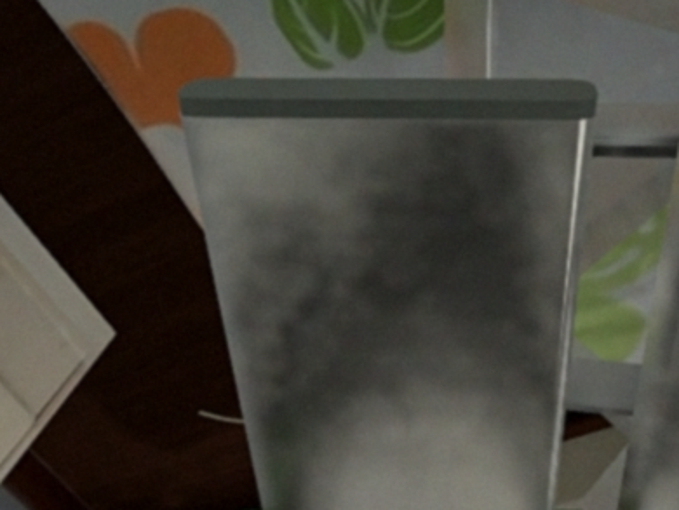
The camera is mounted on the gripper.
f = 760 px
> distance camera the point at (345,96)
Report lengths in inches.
Approximately 4.0 inches
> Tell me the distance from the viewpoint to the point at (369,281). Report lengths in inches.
Approximately 4.5 inches
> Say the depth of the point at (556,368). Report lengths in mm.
Approximately 115 millimetres
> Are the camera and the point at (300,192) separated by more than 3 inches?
Yes
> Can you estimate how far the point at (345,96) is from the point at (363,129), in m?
Approximately 0.005 metres
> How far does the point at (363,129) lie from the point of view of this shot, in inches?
Approximately 4.0 inches
